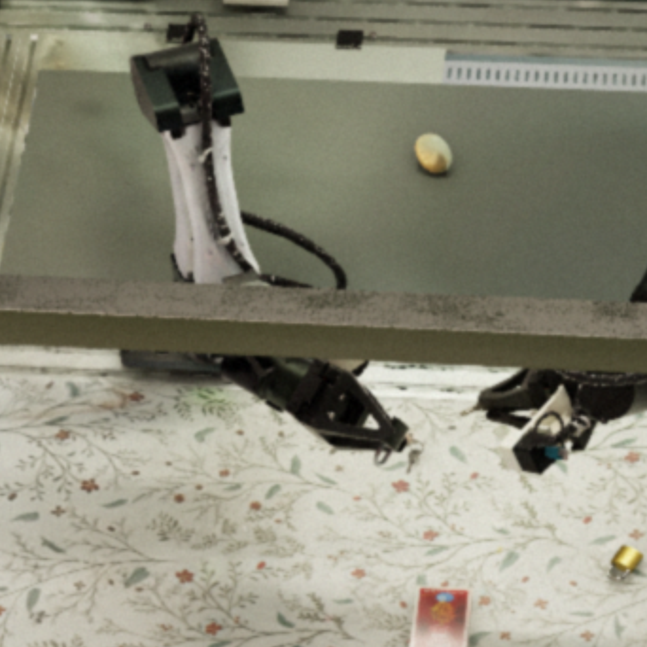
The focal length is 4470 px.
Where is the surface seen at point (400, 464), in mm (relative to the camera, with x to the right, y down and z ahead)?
(81, 149, 4726)

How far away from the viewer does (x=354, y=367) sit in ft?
14.869

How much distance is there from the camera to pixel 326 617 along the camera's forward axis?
4.596m

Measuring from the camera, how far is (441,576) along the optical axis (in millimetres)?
4624

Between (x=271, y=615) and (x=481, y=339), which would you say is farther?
(x=271, y=615)

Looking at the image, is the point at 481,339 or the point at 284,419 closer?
the point at 481,339

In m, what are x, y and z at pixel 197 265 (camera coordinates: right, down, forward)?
(-0.129, -0.059, 4.570)

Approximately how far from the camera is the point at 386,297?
358.4 cm

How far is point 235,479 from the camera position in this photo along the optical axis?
472.4 cm

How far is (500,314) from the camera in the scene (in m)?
3.555

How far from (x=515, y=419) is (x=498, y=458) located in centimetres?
26.0

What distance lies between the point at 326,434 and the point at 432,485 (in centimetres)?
26.4

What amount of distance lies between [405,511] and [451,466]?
77 mm

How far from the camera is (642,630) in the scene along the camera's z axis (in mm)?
4562

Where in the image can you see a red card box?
[447,625]

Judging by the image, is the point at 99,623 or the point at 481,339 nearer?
the point at 481,339

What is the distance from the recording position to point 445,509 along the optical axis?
468.2cm

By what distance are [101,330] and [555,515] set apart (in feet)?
3.839
